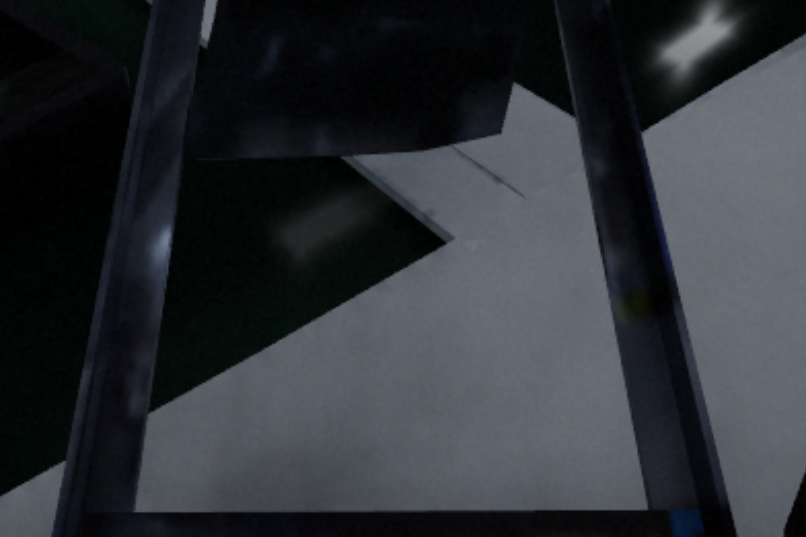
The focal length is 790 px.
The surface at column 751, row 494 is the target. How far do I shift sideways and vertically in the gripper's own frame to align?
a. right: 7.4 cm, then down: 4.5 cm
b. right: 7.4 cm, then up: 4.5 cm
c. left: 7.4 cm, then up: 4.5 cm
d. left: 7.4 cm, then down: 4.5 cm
a.
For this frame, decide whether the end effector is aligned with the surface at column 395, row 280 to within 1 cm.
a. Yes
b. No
b.
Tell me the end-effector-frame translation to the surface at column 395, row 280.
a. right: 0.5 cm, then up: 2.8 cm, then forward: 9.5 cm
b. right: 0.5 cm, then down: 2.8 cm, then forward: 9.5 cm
b.
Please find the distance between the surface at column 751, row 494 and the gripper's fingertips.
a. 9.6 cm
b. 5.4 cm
a.
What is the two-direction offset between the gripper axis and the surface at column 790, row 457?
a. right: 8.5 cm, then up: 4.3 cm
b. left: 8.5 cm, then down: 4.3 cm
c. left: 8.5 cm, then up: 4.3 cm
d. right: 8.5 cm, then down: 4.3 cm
d.
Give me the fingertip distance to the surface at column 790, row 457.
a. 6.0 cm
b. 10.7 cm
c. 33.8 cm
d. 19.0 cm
b.
